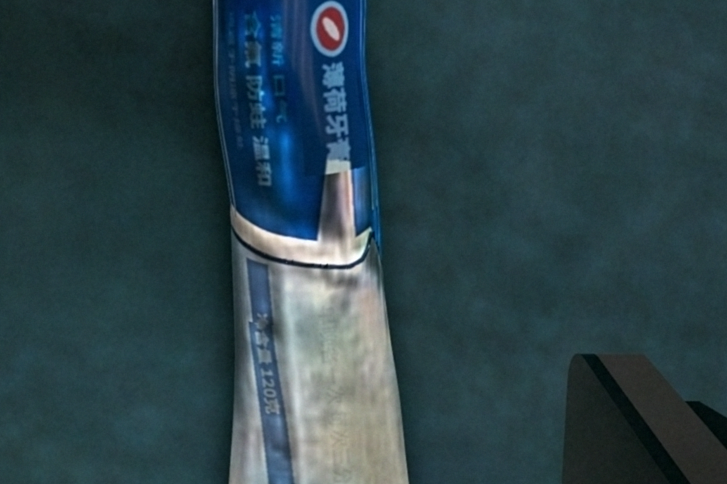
To bring the fingertips to point <594, 22>, the gripper must move 7.7 cm right, 4.1 cm up and 12.7 cm forward.
The fingertips would draw even with point <458, 426> after a forward move of 12.7 cm.
The in-plane displacement between the gripper axis and point <458, 426> amounts to 4.5 cm right and 7.4 cm down.
